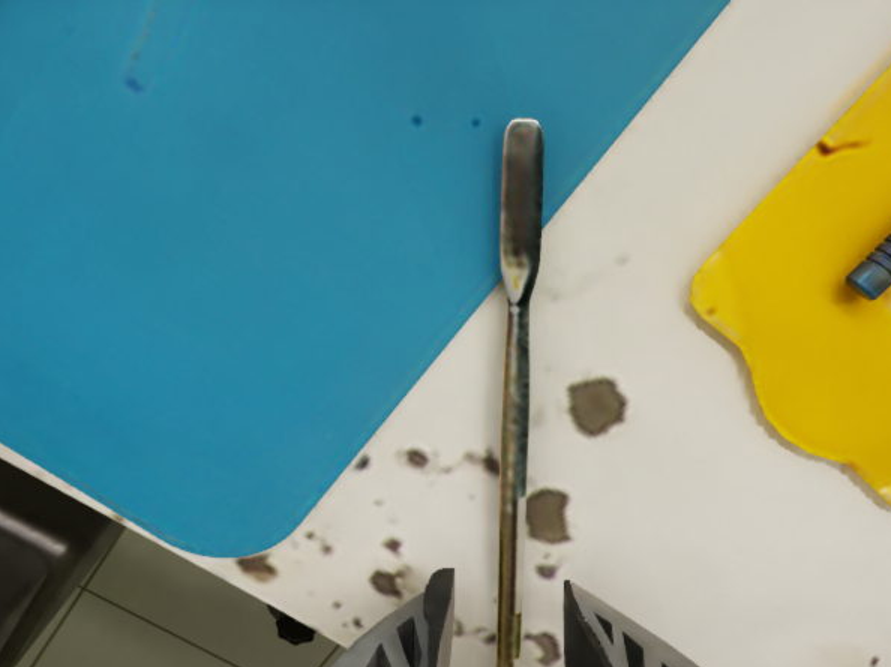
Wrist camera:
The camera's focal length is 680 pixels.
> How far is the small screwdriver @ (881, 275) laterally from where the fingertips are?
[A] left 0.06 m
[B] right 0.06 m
B
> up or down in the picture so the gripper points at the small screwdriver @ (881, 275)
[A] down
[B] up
B
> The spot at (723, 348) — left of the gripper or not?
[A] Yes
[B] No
B
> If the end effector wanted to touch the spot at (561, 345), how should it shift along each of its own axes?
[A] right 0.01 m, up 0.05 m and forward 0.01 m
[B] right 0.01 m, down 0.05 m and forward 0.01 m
A
